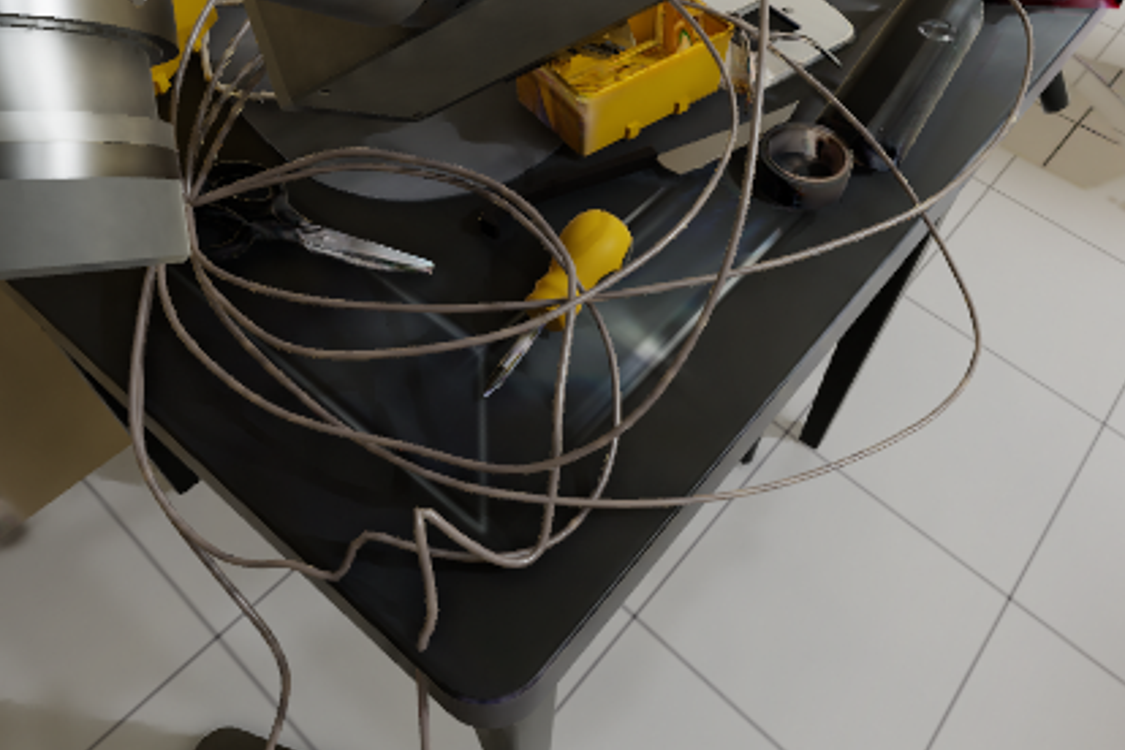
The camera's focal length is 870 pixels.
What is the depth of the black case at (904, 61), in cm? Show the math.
Real size ≈ 5.0 cm
Edges: (872, 42), (945, 85)
Size in pixels = √((945 - 872)² + (85 - 42)²) = 85 px
Distance from the camera = focal length · real size / size in pixels = 870 · 5.0 / 85 = 51.2 cm
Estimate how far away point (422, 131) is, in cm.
45.8
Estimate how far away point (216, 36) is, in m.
0.491
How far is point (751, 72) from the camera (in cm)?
50.1
